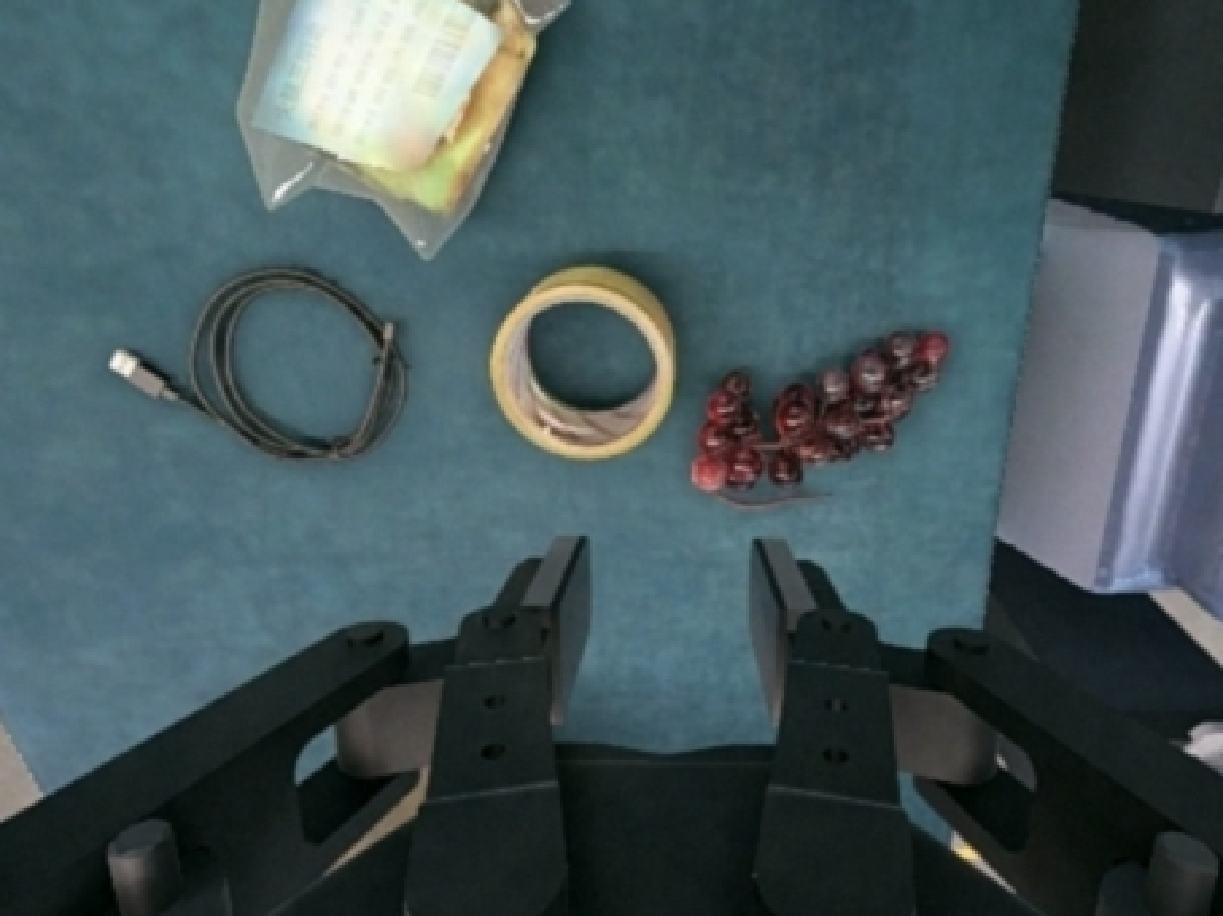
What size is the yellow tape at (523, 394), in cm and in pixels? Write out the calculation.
Actual size ≈ 9.9 cm
Opposite edges: (581, 266), (581, 458)
Size in the image = 458 − 266 = 192 px
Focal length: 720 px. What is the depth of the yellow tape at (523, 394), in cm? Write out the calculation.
Distance = focal length × actual size ÷ size in the image = 720 × 9.9 ÷ 192 = 37.1 cm
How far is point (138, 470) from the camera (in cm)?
44.2
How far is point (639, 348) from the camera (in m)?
0.41
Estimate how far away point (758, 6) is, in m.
0.34
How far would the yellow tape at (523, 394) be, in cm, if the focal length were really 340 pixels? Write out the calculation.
Distance = focal length × actual size ÷ size in the image = 340 × 9.9 ÷ 192 = 17.5 cm
